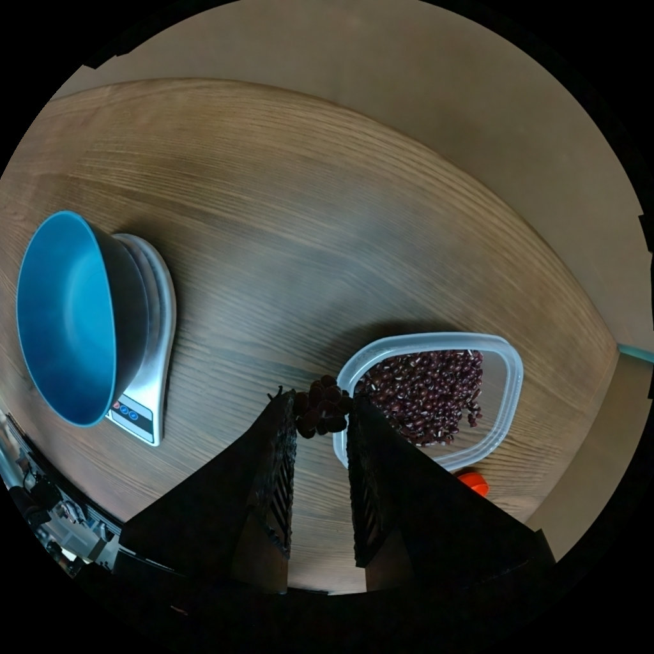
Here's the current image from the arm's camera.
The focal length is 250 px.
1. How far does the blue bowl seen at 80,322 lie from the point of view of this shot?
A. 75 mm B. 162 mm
B
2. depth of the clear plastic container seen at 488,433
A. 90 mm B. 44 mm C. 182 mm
C
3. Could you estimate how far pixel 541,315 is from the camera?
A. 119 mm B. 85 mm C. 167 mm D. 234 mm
D
